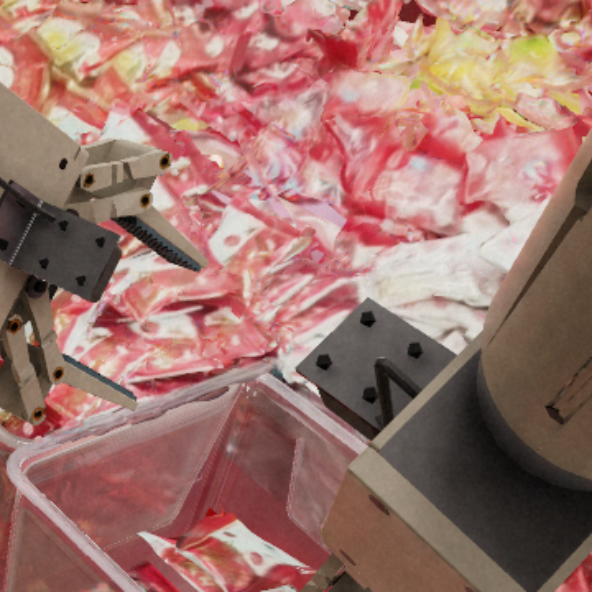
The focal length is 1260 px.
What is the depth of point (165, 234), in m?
0.548
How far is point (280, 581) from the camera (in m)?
0.698
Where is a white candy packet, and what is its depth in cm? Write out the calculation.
Pixel: (423, 265)
Edges: (368, 279), (468, 266)
Size in the image = √((468 - 368)² + (279 - 266)²) = 101 px
Real size ≈ 5.8 cm
Distance = focal length × real size / size in the image = 1260 × 5.8 / 101 = 72.4 cm
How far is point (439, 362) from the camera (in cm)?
30.5
